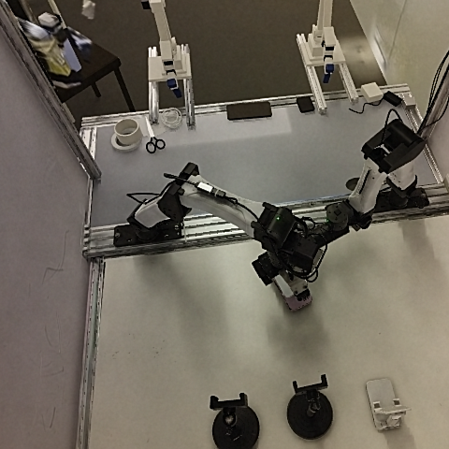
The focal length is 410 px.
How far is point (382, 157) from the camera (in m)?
0.956
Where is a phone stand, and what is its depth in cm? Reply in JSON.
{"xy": [377, 394], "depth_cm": 102.9}
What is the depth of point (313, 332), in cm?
111.6
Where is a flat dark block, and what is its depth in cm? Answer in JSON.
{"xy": [257, 112], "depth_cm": 152.0}
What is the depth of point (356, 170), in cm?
140.1
